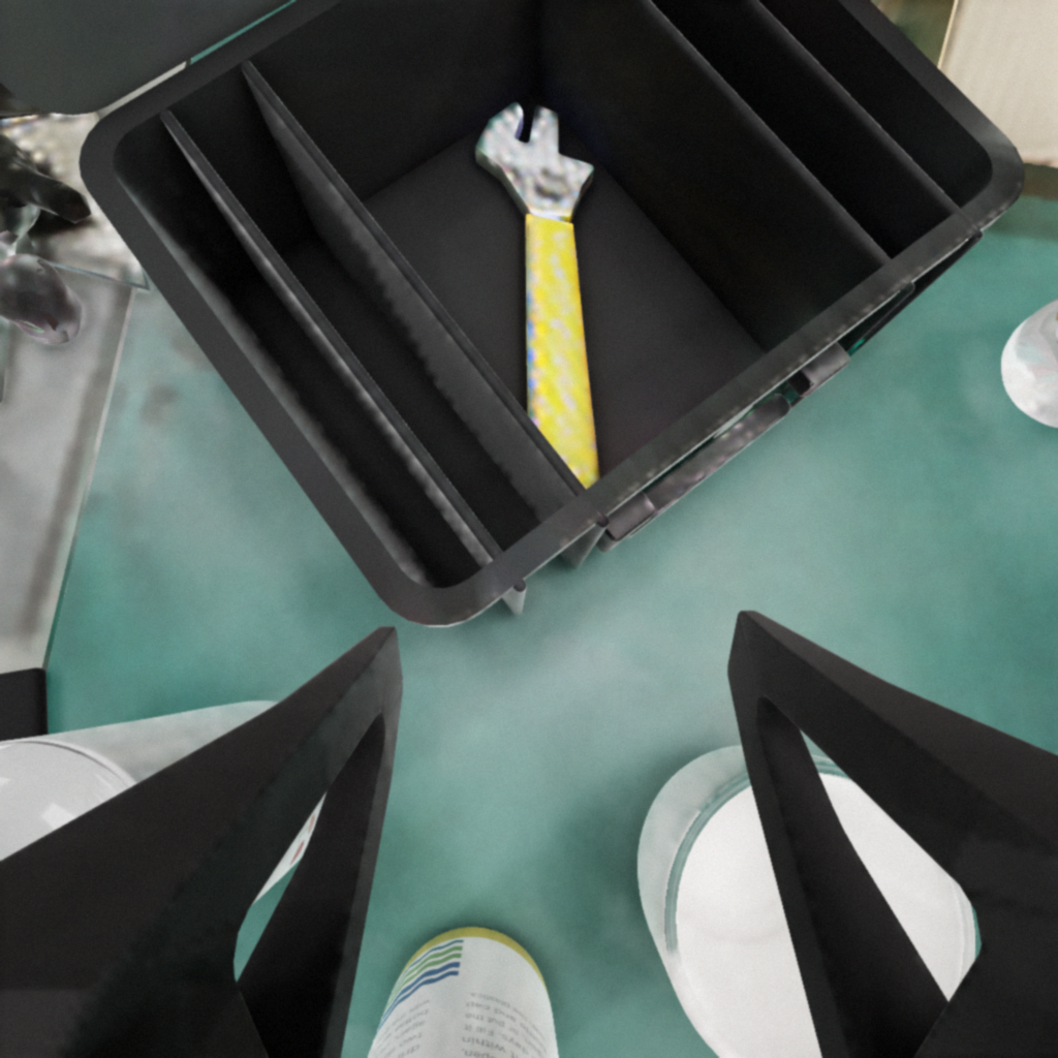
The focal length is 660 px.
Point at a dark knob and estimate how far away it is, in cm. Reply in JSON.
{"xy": [42, 320], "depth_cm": 30.3}
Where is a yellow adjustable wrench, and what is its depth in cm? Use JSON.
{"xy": [549, 341], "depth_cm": 29.9}
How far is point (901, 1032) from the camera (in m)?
0.08
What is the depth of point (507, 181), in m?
0.32
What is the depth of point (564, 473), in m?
0.21
